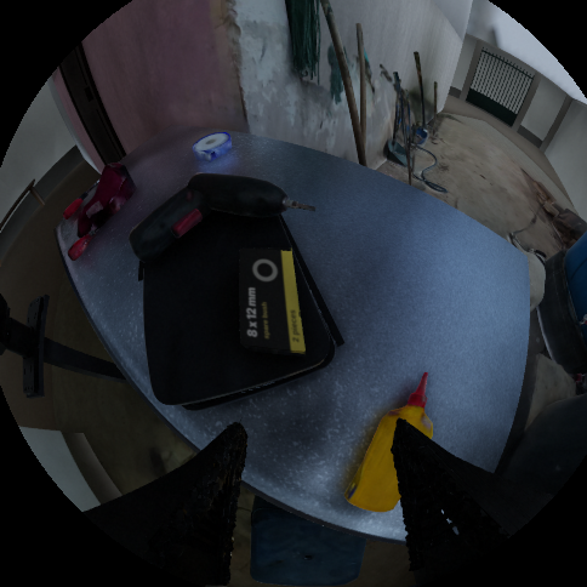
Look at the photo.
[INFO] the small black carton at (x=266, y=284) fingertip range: 11.8 cm
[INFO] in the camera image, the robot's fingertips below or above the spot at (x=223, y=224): below
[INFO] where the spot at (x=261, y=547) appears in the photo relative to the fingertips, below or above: below
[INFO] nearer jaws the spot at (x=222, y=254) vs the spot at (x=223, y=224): the spot at (x=222, y=254)
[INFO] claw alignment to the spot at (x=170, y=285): left by 14.7 cm; up by 2.8 cm
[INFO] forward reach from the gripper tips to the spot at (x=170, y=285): 13.0 cm
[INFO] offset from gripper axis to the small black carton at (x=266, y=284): left by 3.8 cm; up by 3.7 cm
